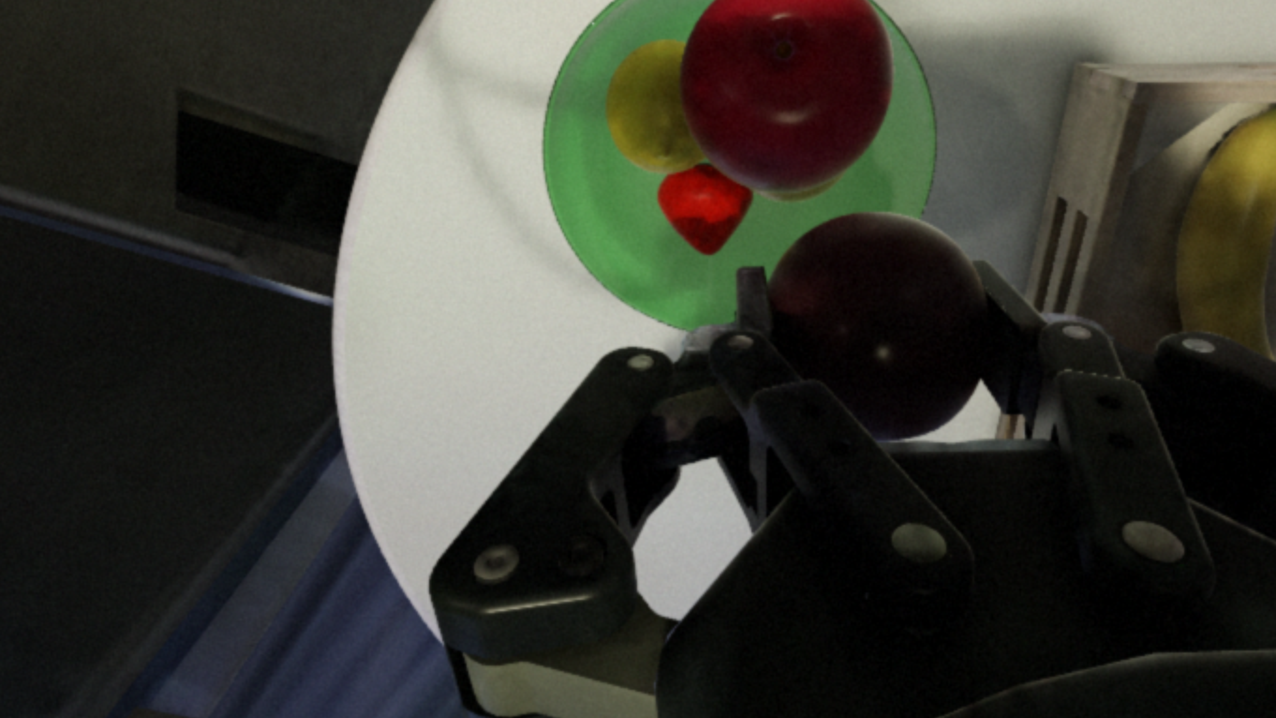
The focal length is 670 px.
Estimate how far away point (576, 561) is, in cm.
7.7
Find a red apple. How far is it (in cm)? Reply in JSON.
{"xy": [808, 59], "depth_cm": 20.9}
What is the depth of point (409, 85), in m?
0.327
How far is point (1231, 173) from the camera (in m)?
0.315
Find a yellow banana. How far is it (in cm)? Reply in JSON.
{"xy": [1256, 154], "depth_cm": 30.9}
